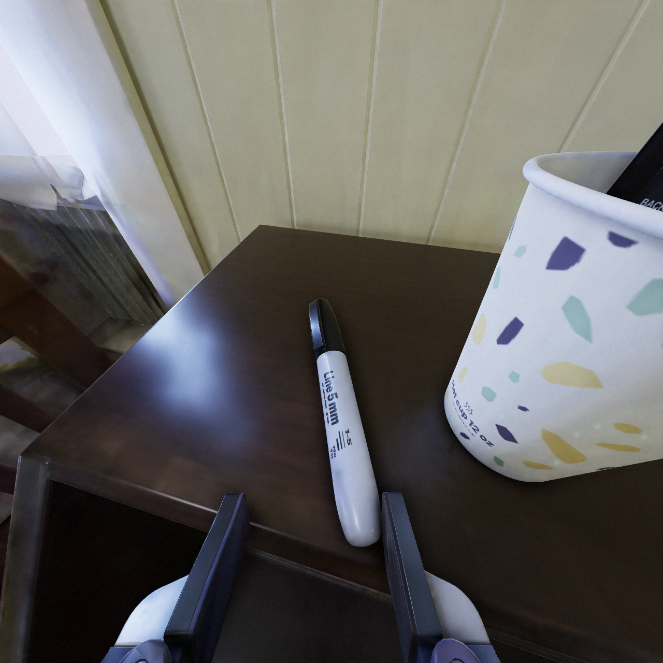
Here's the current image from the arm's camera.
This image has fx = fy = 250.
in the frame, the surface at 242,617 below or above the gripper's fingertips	Below.
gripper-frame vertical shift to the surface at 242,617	Down 10.1 in.
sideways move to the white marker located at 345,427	Right 0.5 in.
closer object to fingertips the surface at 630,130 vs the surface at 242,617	The surface at 242,617.
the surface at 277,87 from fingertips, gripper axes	Left 1.7 in, up 9.3 in, forward 8.3 in.
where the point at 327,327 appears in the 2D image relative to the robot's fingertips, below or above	Above.
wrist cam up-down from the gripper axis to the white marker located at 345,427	Up 0.8 in.
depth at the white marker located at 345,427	4.4 in.
